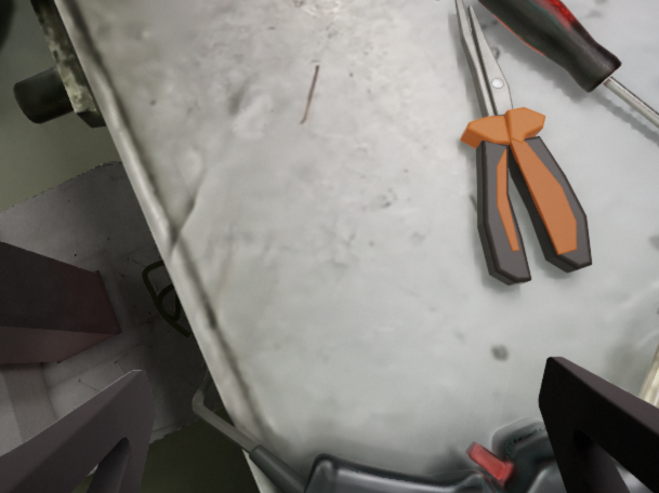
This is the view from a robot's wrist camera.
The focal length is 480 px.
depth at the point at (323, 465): 24.1 cm
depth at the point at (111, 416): 9.2 cm
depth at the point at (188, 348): 80.0 cm
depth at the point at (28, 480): 6.8 cm
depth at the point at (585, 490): 9.4 cm
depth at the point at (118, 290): 82.2 cm
